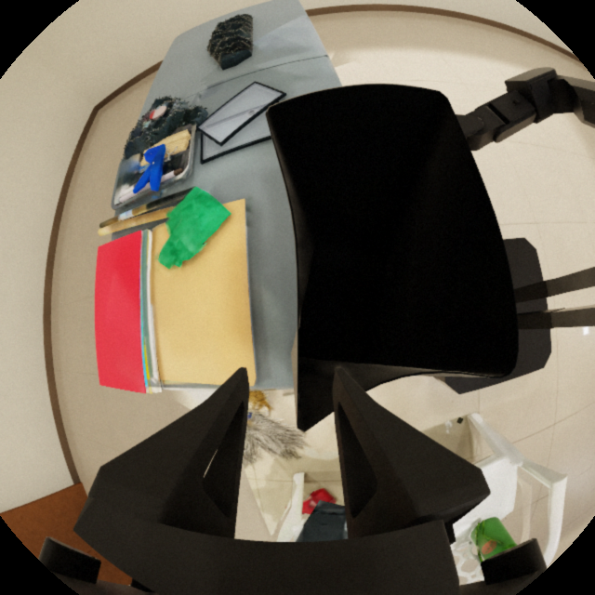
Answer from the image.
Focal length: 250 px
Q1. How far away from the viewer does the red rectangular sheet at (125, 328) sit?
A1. 52.0 cm

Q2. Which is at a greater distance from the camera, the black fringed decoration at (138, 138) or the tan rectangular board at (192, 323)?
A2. the black fringed decoration

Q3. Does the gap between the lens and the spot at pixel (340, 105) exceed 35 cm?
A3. no

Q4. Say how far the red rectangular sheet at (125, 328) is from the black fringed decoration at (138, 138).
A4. 58.3 cm

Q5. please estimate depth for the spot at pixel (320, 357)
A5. 46.0 cm

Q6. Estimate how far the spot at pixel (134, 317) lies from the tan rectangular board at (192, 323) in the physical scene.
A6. 16.9 cm

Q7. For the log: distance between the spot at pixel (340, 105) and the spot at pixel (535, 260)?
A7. 122.4 cm

